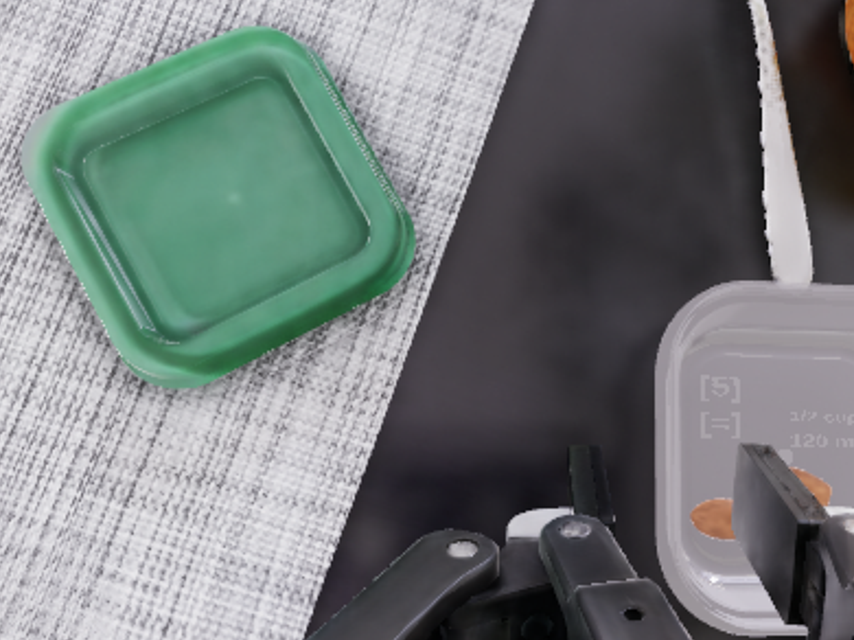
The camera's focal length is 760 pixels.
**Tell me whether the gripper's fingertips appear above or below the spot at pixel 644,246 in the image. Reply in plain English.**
In the image, the gripper's fingertips are below the spot at pixel 644,246.

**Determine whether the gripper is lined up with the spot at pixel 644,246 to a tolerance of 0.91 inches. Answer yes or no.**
No

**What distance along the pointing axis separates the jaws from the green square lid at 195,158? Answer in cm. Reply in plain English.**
To be level with the green square lid at 195,158, the gripper must still advance 7.2 centimetres.

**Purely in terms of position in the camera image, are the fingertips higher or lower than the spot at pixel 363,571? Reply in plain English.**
The fingertips are higher in the camera image.

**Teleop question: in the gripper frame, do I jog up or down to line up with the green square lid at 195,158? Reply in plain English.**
To aim directly at the green square lid at 195,158, the end effector must shift, in its own frame, up.

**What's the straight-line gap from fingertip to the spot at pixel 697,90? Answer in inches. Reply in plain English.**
The distance separating the spot at pixel 697,90 from the fingertips is 5.5 inches.

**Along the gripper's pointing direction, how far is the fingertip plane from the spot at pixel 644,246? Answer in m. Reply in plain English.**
The approach depth from the fingertips to the spot at pixel 644,246 is about 0.081 metres.

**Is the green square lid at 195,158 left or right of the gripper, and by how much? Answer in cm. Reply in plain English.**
Compared with the fingertips, the green square lid at 195,158 sits off to the side by 12.6 centimetres to the left.

